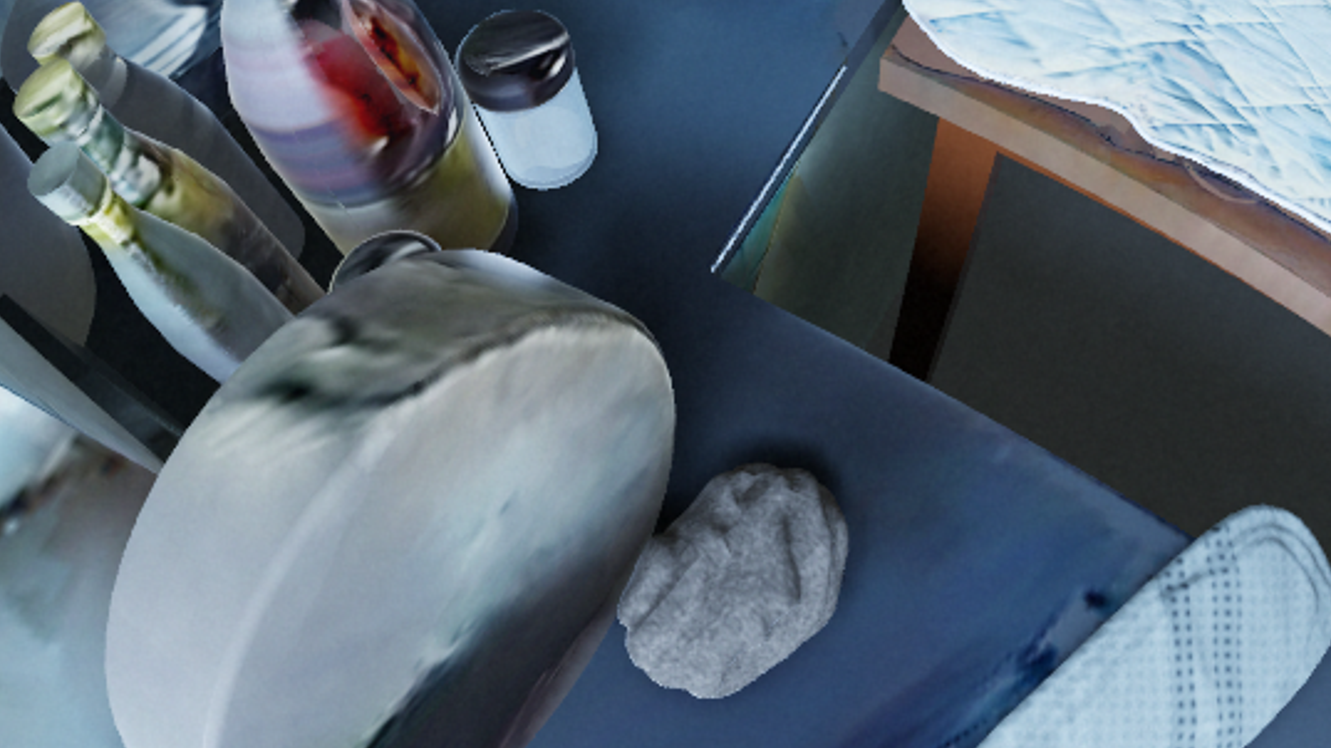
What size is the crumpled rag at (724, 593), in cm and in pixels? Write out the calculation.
True size ≈ 13.2 cm
Endpoints: (644, 671), (830, 493)
Size in pixels = √((830 − 644)² + (671 − 493)²) = 257 px
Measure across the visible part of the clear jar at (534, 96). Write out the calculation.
True size ≈ 6.5 cm
Endpoints: (483, 122), (577, 75)
Size in pixels = √((577 − 483)² + (122 − 75)²) = 105 px
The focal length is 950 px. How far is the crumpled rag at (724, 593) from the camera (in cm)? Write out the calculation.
Depth = focal length × true size / size in pixels = 950 × 13.2 / 257 = 48.8 cm
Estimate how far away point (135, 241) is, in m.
0.379
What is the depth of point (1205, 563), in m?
0.431
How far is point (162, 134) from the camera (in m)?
0.495
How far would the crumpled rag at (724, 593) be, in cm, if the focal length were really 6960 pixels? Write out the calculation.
Depth = focal length × true size / size in pixels = 6960 × 13.2 / 257 = 357.5 cm
